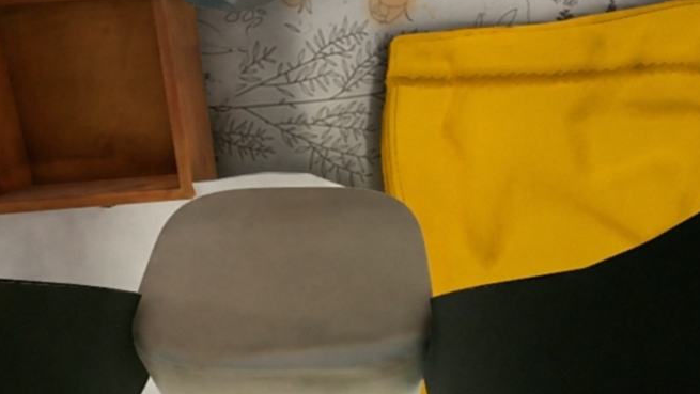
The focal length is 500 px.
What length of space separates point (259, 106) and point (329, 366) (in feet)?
0.604

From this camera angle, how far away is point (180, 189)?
0.648 ft

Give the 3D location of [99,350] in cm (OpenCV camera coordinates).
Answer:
(-3.8, 2.3, 7.3)

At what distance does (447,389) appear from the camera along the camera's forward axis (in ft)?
0.244

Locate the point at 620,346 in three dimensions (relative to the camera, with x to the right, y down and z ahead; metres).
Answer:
(0.017, 0.009, 0.031)

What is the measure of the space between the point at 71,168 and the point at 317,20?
136 millimetres

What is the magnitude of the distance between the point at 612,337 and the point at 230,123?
229 mm

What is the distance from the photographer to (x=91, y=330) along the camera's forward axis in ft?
0.231

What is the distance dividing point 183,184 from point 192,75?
5.1 centimetres

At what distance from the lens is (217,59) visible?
237 mm

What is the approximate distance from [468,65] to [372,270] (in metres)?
0.171

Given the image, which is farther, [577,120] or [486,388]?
[577,120]

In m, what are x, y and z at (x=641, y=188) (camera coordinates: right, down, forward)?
(0.143, -0.004, 0.251)

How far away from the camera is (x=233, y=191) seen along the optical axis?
10.8cm

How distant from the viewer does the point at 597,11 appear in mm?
245

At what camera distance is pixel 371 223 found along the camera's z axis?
0.101 meters

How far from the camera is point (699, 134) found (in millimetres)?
242

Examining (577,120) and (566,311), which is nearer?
(566,311)

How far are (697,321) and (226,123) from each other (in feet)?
0.772

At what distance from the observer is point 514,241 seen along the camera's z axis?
245 millimetres
